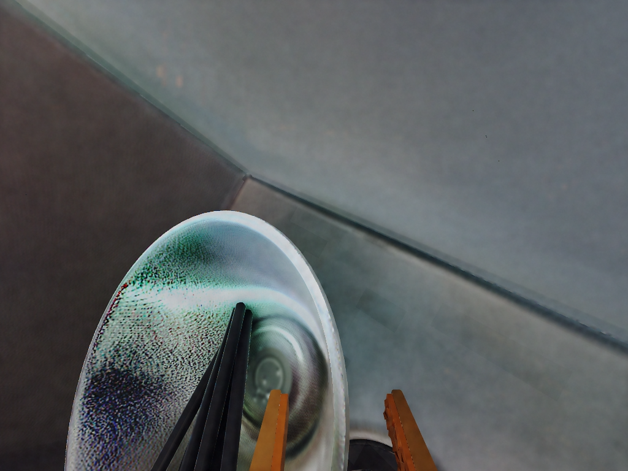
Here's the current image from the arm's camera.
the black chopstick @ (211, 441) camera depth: 0.158 m.
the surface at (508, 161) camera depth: 0.066 m.
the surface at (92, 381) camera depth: 0.202 m.
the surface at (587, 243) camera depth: 0.079 m.
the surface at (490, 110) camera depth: 0.055 m.
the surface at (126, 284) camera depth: 0.212 m.
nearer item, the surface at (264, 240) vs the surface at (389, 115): The surface at (389, 115).
